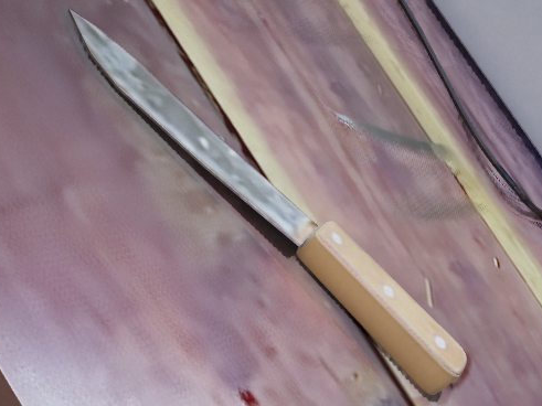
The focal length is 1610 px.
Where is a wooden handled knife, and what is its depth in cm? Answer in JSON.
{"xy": [365, 298], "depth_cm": 74.1}
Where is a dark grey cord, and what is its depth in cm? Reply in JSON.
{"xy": [444, 75], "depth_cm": 93.7}
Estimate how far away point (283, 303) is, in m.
0.72
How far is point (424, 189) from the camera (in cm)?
85.8
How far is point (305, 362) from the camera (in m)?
0.71
